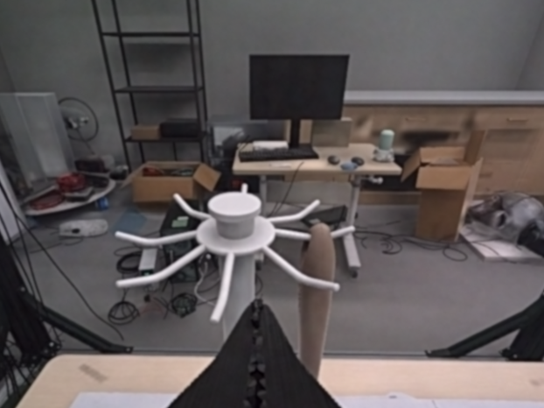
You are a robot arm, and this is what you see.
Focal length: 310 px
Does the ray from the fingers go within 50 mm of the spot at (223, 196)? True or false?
true
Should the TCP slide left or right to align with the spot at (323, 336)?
right
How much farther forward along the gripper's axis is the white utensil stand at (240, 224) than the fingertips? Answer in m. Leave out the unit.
0.055
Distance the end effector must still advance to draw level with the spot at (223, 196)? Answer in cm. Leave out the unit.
7.0
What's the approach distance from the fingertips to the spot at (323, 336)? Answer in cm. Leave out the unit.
5.8
